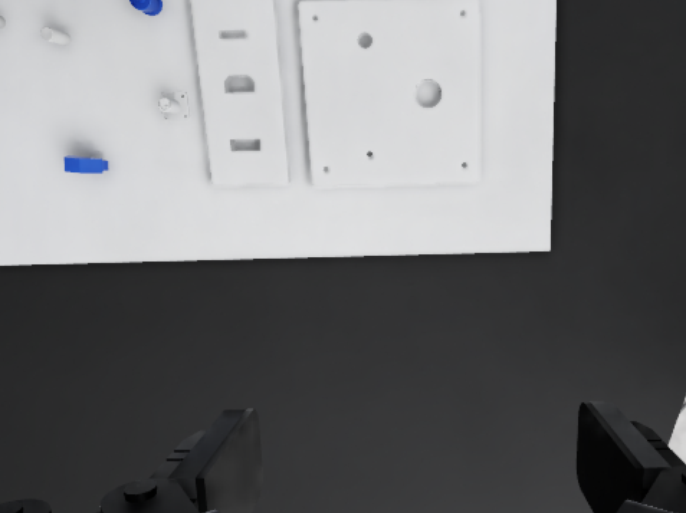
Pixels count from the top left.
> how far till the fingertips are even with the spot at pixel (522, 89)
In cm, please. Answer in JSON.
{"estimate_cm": 26.9}
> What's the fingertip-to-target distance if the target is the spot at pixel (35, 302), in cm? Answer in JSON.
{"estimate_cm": 40.2}
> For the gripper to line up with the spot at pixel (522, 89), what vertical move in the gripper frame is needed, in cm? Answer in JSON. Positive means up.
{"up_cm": 11.9}
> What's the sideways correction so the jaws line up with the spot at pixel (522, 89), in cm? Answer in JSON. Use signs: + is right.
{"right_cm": 6.9}
